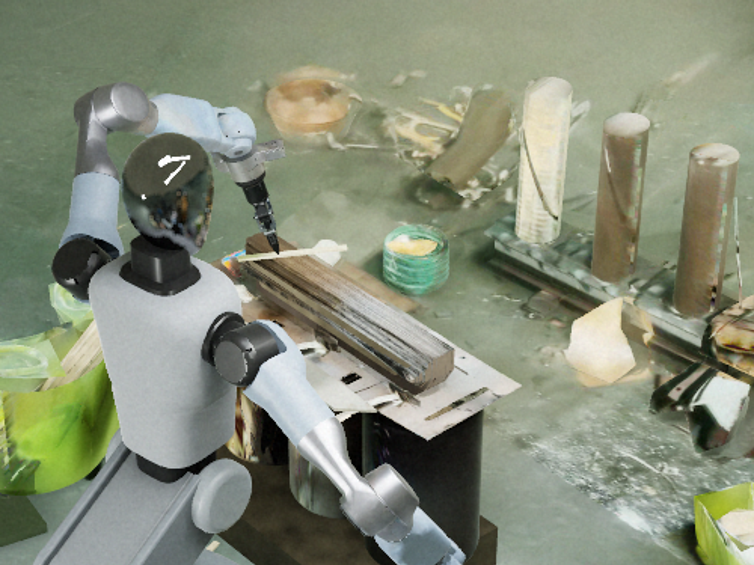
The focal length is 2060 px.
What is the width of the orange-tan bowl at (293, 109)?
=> 0.27 m
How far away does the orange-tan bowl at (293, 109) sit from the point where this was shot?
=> 6.39 m
